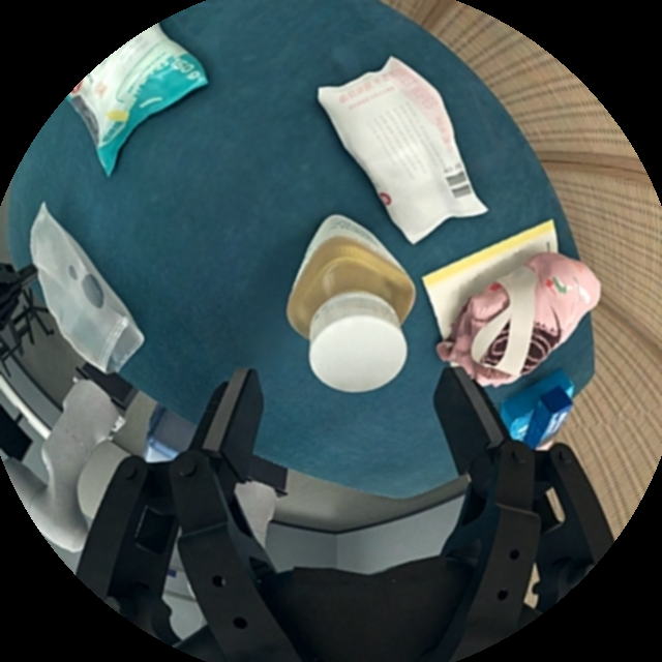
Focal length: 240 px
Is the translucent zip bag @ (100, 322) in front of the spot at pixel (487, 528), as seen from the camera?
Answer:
no
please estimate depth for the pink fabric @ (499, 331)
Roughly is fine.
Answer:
Somewhere near 20 cm.
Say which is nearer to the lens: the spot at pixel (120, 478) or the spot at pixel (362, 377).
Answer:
Looks like the spot at pixel (120, 478).
